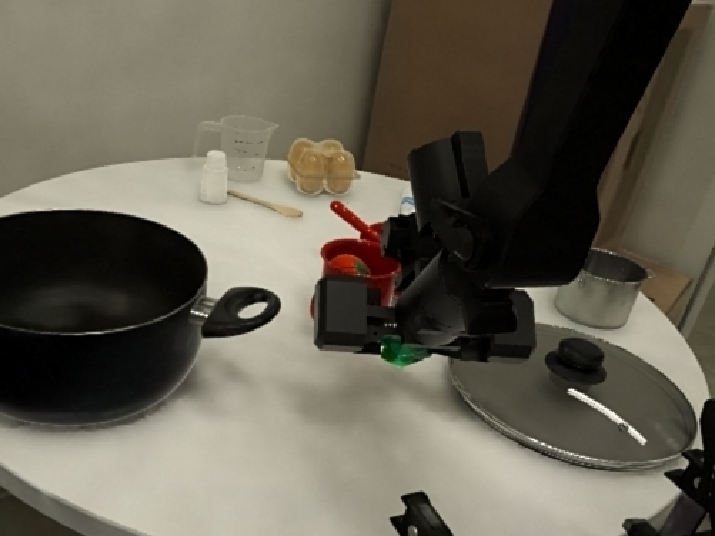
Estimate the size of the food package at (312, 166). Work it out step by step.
Physical size ≈ 11.1 cm
Endpoints: (287, 166), (355, 166)
Apparent size = 355 - 287 = 68 px
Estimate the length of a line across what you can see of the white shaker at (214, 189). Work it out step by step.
Physical size ≈ 5.6 cm
Endpoints: (212, 205), (217, 166)
Apparent size = √((217 - 212)² + (205 - 166)²) = 39 px
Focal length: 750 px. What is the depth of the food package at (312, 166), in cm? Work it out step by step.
Distance = focal length × physical size / apparent size = 750 × 11.1 / 68 = 122.4 cm
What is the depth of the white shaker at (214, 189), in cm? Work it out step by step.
Distance = focal length × physical size / apparent size = 750 × 5.6 / 39 = 107.7 cm
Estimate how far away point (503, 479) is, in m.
0.65
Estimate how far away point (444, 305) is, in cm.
53.3
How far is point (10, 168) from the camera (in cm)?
126.1
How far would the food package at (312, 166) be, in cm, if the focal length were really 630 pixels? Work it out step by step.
Distance = focal length × physical size / apparent size = 630 × 11.1 / 68 = 102.8 cm
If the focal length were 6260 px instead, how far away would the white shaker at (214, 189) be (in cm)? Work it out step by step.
Distance = focal length × physical size / apparent size = 6260 × 5.6 / 39 = 898.9 cm
